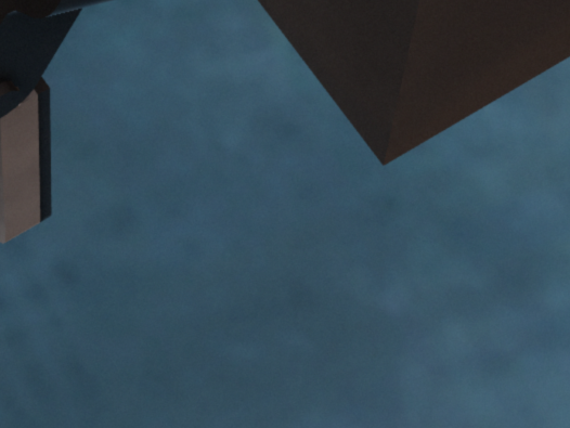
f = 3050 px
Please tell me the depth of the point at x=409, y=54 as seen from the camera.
206 mm
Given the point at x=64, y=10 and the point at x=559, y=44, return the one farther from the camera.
The point at x=64, y=10
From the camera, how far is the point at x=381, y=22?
207 mm
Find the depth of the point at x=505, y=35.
214 mm
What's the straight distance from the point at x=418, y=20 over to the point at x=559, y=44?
23 mm
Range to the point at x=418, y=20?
202 mm
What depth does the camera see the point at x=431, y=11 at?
202 mm
